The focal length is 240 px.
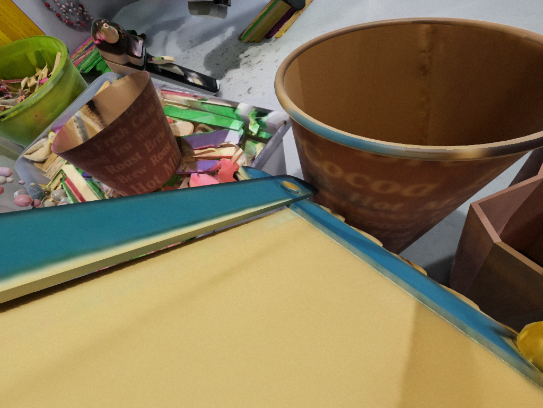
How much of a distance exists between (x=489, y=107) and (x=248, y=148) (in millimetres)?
128

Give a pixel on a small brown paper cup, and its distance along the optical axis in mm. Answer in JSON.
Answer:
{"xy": [124, 128], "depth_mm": 126}

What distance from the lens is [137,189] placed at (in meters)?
0.156

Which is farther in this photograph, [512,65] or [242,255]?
[512,65]

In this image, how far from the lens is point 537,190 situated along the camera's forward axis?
0.105 metres

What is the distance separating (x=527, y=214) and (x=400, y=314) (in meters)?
0.116

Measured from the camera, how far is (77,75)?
313 mm

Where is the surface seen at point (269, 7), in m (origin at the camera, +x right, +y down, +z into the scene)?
(-0.004, -0.314, 0.383)

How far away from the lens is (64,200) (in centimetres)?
19.2

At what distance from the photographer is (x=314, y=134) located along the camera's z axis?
0.222 feet

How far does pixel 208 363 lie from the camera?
0.031 metres

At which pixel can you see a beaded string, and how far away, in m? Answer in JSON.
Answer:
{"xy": [24, 198], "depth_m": 0.157}

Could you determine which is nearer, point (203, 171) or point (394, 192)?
point (394, 192)

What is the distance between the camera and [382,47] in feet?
0.346

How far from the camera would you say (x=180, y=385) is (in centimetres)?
2.8

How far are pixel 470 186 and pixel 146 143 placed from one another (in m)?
0.150

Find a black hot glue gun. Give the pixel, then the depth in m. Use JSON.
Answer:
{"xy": [127, 49], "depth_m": 0.208}

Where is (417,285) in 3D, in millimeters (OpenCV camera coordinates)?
(39, 22, 64)

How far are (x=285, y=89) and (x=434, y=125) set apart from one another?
80 millimetres

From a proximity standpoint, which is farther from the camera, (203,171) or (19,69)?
(19,69)
